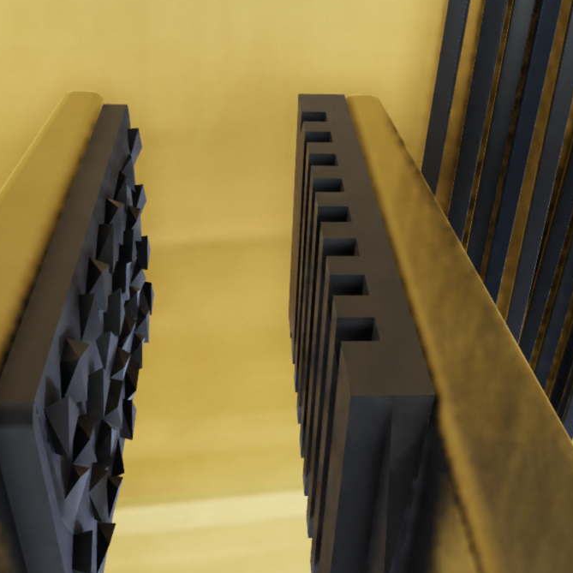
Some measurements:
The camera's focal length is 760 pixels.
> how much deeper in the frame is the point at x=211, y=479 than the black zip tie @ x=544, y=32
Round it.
0.05 m
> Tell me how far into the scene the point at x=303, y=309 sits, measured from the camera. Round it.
0.06 m
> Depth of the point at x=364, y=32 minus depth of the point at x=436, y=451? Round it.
0.07 m
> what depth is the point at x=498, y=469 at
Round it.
0.03 m
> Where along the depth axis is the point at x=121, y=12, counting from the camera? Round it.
0.10 m
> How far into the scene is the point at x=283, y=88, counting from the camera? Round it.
0.11 m
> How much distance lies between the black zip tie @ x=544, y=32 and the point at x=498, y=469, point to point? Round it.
0.08 m
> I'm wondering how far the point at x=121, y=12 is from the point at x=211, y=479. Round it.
0.09 m
